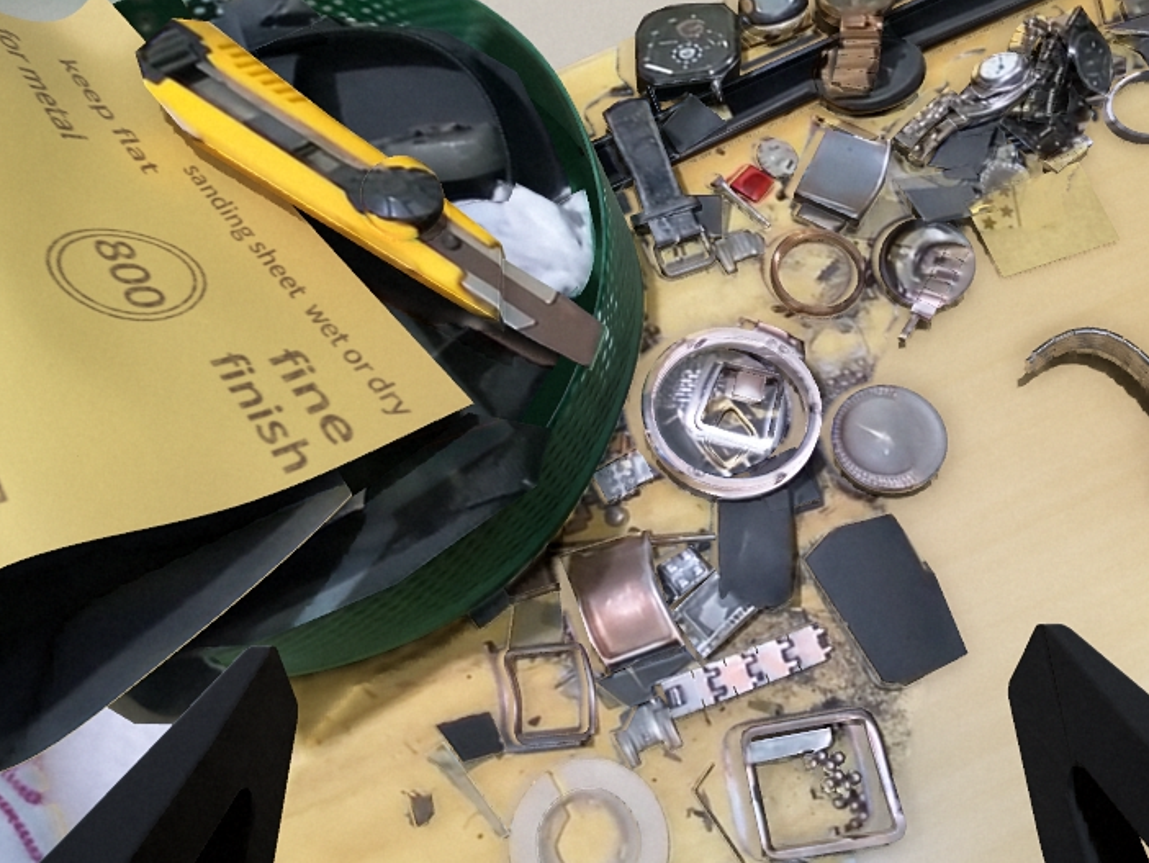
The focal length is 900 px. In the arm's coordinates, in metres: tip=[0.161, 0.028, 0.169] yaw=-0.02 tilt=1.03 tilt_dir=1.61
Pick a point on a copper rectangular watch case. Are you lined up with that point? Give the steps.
Copper rectangular watch case: at (644, 621)
Where the gripper would land if lowered straight down: (679, 698)
Offset right in the picture ≈ -0.011 m
Offset up in the picture ≈ 0.024 m
Picture right, in the arm's axes = (cos(yaw), sin(yaw)) = (cos(-0.02), sin(-0.02)) = (1.000, -0.020)
Picture up, in the arm's axes = (-sin(yaw), cos(yaw)) = (0.020, 1.000)
Move = offset right × picture right + offset up × picture up = -0.011 × (1.000, -0.020) + 0.024 × (0.020, 1.000) = (-0.011, 0.024) m
Goal = tip + move = (0.161, 0.028) + (-0.011, 0.024) = (0.150, 0.052) m
Length of the move = √((-0.011)² + 0.024²) = 0.026 m
Lined up (within 0.02 m)? 0.026 ≥ 0.02, so no
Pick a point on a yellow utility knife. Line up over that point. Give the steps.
Yellow utility knife: at (288, 162)
Where the gripper would land if lowered straight down: (679, 698)
Offset right in the picture ≈ -0.121 m
Offset up in the picture ≈ 0.162 m
Picture right, in the arm's axes = (cos(yaw), sin(yaw)) = (cos(-0.02), sin(-0.02)) = (1.000, -0.020)
Picture up, in the arm's axes = (-sin(yaw), cos(yaw)) = (0.020, 1.000)
Move = offset right × picture right + offset up × picture up = -0.121 × (1.000, -0.020) + 0.162 × (0.020, 1.000) = (-0.118, 0.164) m
Goal = tip + move = (0.161, 0.028) + (-0.118, 0.164) = (0.043, 0.192) m
Length of the move = √((-0.118)² + 0.164²) = 0.202 m
Lined up already (within 0.02 m)? 0.202 ≥ 0.02, so no
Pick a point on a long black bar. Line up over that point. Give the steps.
Long black bar: at (959, 17)
Where the gripper would land if lowered straight down: (679, 698)
Offset right in the picture ≈ 0.124 m
Offset up in the picture ≈ 0.273 m
Picture right, in the arm's axes = (cos(yaw), sin(yaw)) = (cos(-0.02), sin(-0.02)) = (1.000, -0.020)
Picture up, in the arm's axes = (-sin(yaw), cos(yaw)) = (0.020, 1.000)
Move = offset right × picture right + offset up × picture up = 0.124 × (1.000, -0.020) + 0.273 × (0.020, 1.000) = (0.129, 0.271) m
Goal = tip + move = (0.161, 0.028) + (0.129, 0.271) = (0.290, 0.299) m
Length of the move = √(0.129² + 0.271²) = 0.300 m
Lined up already (within 0.02 m)? 0.300 ≥ 0.02, so no
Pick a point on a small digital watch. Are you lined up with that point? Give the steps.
Small digital watch: at (760, 2)
Where the gripper would land if lowered straight down: (679, 698)
Offset right in the picture ≈ 0.040 m
Offset up in the picture ≈ 0.280 m
Picture right, in the arm's axes = (cos(yaw), sin(yaw)) = (cos(-0.02), sin(-0.02)) = (1.000, -0.020)
Picture up, in the arm's axes = (-sin(yaw), cos(yaw)) = (0.020, 1.000)
Move = offset right × picture right + offset up × picture up = 0.040 × (1.000, -0.020) + 0.280 × (0.020, 1.000) = (0.046, 0.279) m
Goal = tip + move = (0.161, 0.028) + (0.046, 0.279) = (0.207, 0.307) m
Length of the move = √(0.046² + 0.279²) = 0.283 m
Lined up (within 0.02 m)? 0.283 ≥ 0.02, so no
